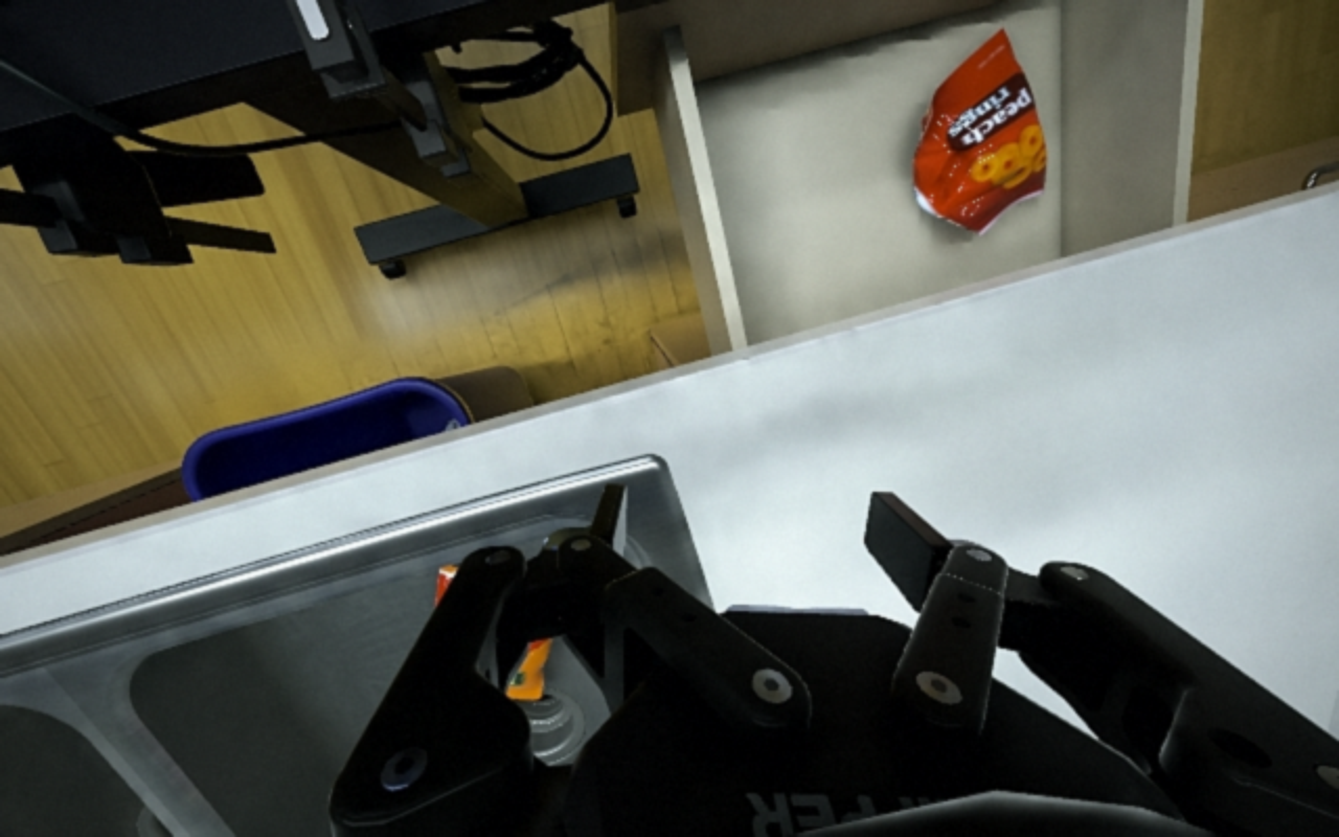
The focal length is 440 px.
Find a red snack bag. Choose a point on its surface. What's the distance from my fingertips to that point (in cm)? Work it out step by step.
Where the fingertips would meet: at (741, 498), depth ≈ 16.8 cm
Red snack bag: at (978, 103), depth ≈ 36.8 cm
Ahead = object depth - fingertip depth = 36.8 - 16.8 = 20.0 cm
Right of the fingertips ≈ 23.0 cm
Down from the fingertips ≈ -29.2 cm
Total distance = √(ahead² + right² + down²) = √(20.0² + 23.0² + (-29.2)²) = 42.2 cm
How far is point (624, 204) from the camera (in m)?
0.98
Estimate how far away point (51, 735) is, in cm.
42.9
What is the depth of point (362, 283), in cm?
101.5
